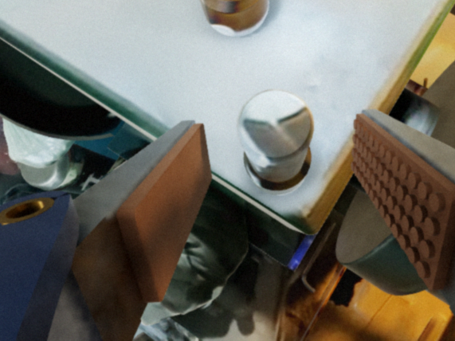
[request] I want to touch the hex key. How should I move, in my own frame?
[reply] right 0.043 m, then down 0.259 m, then forward 0.201 m
[request] How should I move, left or right, to get my gripper in line with the spot at pixel (408, 263)?
[reply] right
[request] To aim straight at the spot at pixel (408, 263), how far up or down in the tool frame should the gripper travel?
[reply] down 0.077 m
